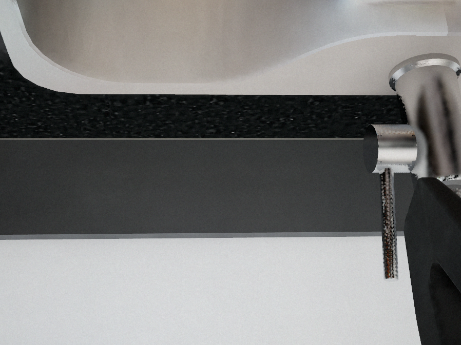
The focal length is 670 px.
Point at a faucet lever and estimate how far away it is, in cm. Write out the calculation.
Location: (378, 143)
Edges: (390, 124), (390, 281)
Size in pixels = 281 - 124 = 157 px
Actual size ≈ 11.2 cm
Distance = focal length * actual size / size in pixels = 670 * 11.2 / 157 = 47.8 cm
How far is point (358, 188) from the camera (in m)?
0.607
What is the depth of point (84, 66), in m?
0.518
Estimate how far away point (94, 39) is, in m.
0.531
